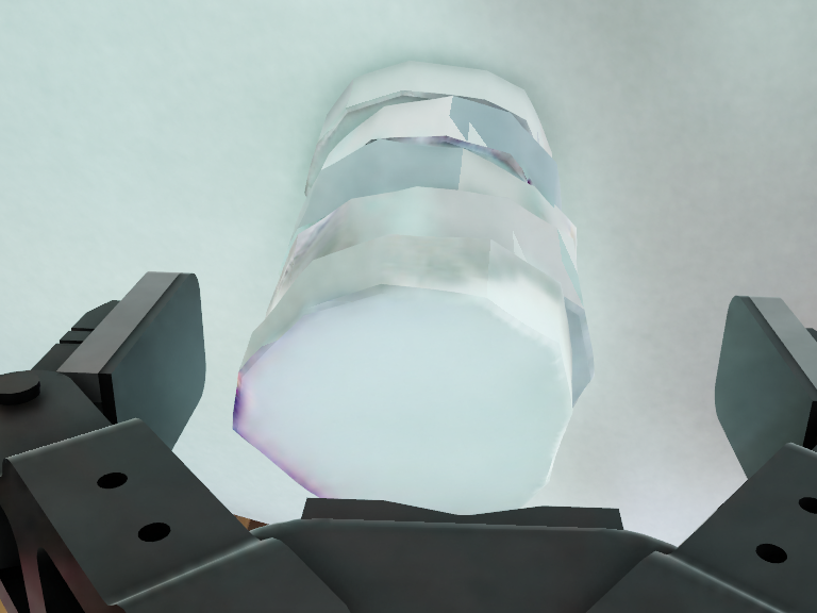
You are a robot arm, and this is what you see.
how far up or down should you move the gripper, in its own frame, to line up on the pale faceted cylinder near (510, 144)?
Up 5 mm.
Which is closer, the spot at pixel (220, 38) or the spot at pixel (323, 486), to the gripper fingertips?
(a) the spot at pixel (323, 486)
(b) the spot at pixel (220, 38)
a
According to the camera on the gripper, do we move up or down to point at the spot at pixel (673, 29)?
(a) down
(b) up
b
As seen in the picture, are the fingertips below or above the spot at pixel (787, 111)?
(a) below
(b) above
a
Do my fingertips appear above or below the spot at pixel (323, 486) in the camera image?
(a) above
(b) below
a
